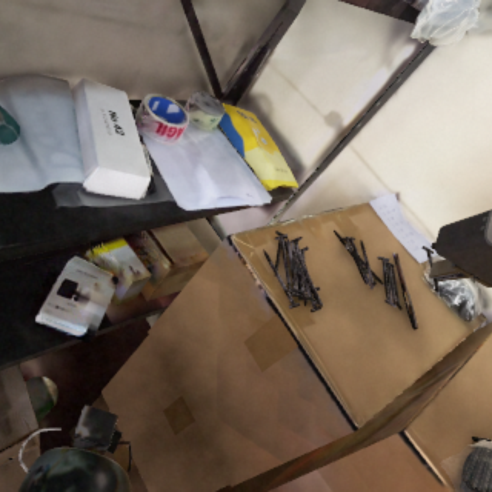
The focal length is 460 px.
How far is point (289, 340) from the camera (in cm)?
58.4
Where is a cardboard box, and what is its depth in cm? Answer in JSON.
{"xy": [162, 437], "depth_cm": 87.2}
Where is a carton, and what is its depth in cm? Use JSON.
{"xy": [259, 415], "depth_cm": 65.3}
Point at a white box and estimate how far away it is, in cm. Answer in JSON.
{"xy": [97, 108], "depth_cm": 74.9}
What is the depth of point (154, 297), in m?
1.145
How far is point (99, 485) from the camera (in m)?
0.495
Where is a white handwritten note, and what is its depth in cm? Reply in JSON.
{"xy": [405, 232], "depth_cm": 85.4}
